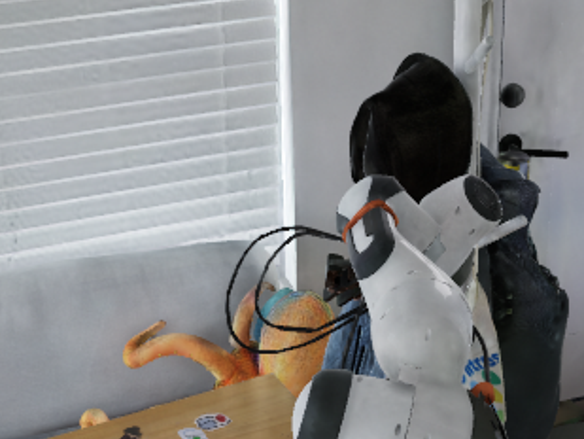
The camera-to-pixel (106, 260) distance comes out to 3.10 m.
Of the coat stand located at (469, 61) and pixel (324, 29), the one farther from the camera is pixel (324, 29).
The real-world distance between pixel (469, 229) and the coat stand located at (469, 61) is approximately 0.39 m.
